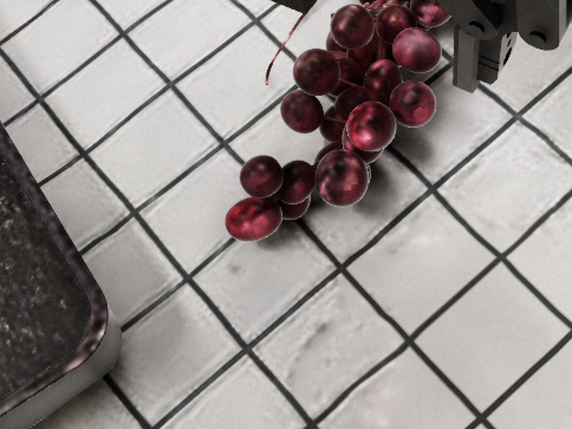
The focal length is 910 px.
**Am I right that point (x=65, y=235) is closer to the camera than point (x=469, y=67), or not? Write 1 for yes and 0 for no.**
0

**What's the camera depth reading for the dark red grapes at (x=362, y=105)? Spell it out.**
Thirty-four centimetres

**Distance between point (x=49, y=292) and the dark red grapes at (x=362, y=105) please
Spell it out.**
Fifteen centimetres

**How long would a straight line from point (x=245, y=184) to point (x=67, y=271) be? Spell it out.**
Eight centimetres

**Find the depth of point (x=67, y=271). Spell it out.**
Thirty-seven centimetres

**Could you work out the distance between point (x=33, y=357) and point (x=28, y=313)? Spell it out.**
Two centimetres

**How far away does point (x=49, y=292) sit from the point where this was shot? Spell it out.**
Thirty-seven centimetres

